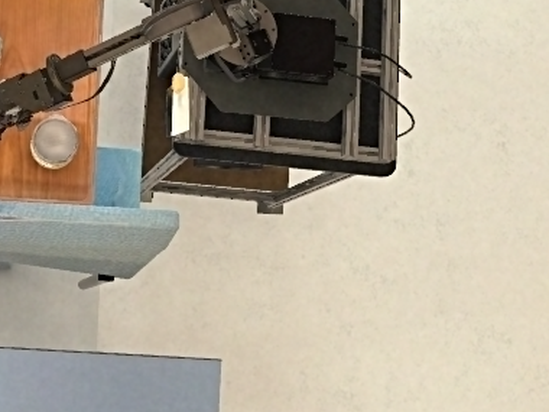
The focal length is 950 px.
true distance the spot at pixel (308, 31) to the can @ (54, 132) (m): 0.40
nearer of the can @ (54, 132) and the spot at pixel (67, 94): spot at pixel (67, 94)
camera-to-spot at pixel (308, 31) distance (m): 1.38
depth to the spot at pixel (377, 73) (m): 1.50
